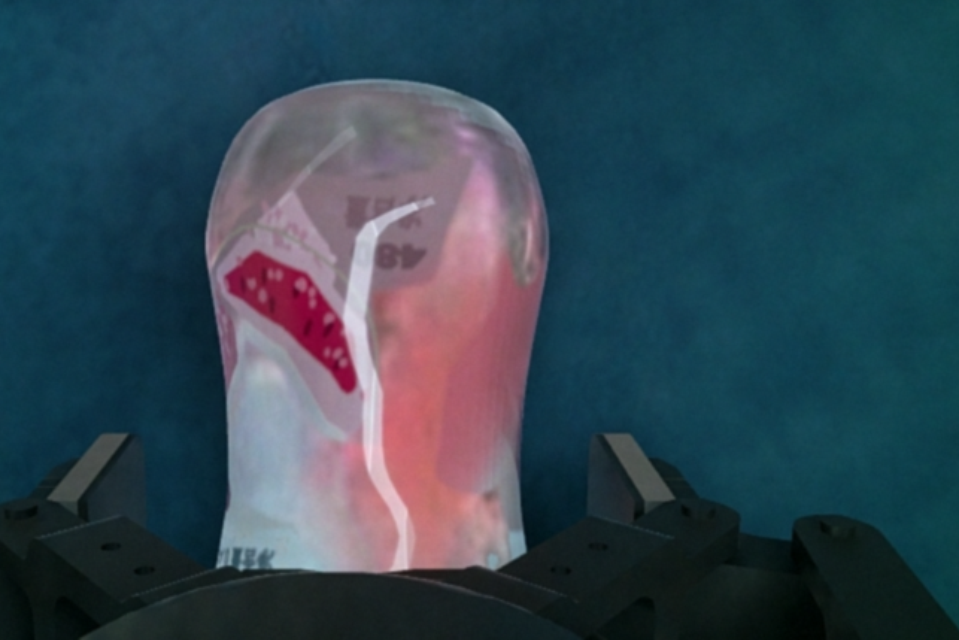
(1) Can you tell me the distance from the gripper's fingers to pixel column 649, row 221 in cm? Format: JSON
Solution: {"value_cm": 8.9}
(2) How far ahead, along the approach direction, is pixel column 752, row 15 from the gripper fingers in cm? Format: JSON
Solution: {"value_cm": 5.6}
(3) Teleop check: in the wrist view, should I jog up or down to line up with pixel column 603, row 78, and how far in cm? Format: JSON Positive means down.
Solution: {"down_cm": -7.7}
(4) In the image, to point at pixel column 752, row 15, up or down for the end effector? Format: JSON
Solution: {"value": "up"}
